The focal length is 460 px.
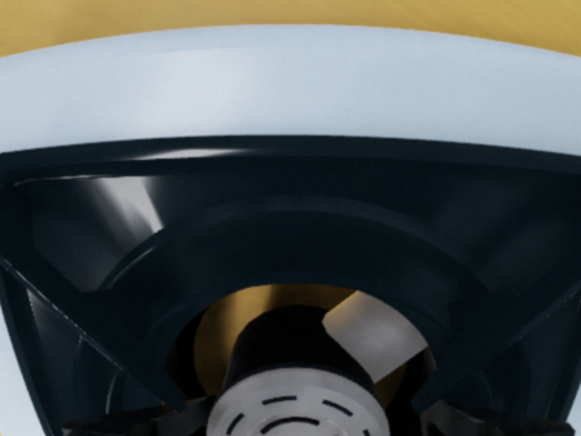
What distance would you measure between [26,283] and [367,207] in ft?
0.323

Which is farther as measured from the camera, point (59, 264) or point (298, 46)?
point (59, 264)

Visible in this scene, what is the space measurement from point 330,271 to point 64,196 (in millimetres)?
90

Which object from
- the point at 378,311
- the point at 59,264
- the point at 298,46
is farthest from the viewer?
the point at 378,311

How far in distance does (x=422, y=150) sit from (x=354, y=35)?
0.119 ft

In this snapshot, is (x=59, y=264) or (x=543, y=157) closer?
(x=543, y=157)

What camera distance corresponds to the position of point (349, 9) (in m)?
0.184

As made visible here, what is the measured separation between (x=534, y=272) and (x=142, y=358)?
12.6cm

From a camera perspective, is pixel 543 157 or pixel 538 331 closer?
pixel 543 157

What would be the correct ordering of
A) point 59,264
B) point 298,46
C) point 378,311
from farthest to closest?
point 378,311 → point 59,264 → point 298,46

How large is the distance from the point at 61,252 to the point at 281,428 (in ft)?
0.315

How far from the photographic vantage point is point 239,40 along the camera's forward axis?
116mm

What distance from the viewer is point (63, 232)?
0.136 metres

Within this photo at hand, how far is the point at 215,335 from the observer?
0.232 metres

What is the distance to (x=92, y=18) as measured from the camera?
0.618ft

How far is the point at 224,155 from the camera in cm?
12.1

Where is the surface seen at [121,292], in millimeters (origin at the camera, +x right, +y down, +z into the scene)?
(-55, 23, 139)

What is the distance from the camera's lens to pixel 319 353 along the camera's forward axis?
156mm

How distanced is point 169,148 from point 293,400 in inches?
3.44

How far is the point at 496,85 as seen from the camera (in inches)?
4.56

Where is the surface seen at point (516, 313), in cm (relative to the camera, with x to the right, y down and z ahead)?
(6.3, 2.6, 11.4)

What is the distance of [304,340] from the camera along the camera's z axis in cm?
16.4

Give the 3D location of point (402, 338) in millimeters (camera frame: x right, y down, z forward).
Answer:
(42, 45, 163)
